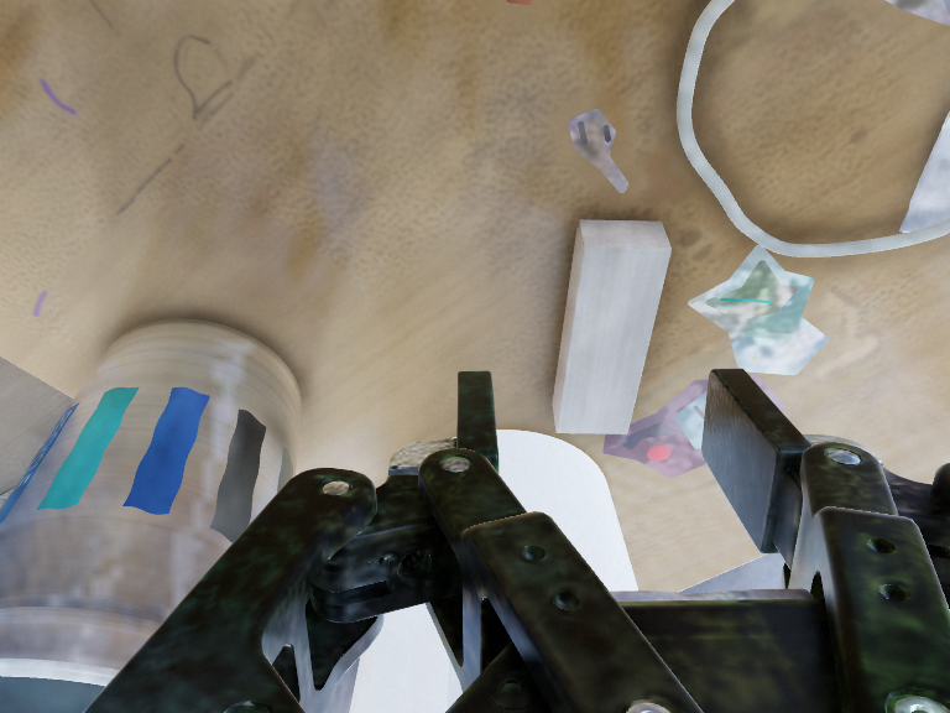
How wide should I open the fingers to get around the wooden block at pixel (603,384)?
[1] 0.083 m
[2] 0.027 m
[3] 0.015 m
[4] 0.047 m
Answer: 2
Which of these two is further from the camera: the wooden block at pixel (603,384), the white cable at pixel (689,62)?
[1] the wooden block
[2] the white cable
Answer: 1
